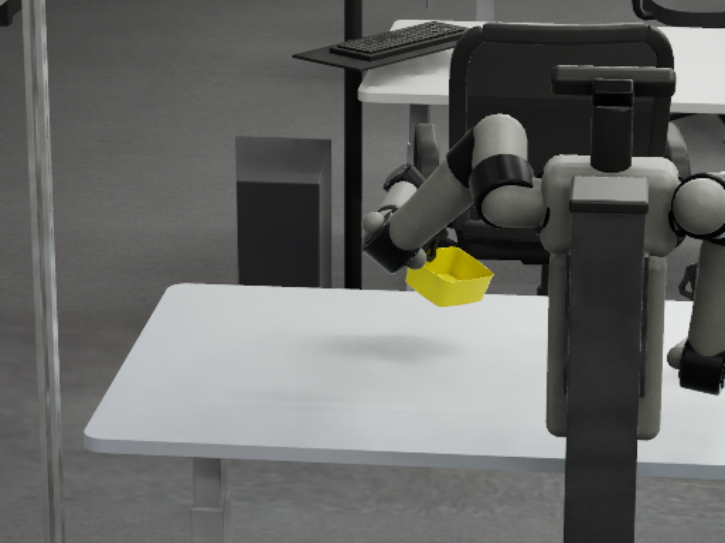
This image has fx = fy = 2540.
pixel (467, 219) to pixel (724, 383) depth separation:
1.98m
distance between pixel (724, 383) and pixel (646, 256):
0.30m
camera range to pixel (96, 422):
4.12m
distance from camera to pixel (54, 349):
4.05m
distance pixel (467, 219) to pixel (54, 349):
1.92m
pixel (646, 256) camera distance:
3.64m
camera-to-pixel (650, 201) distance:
3.64m
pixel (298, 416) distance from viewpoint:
4.14m
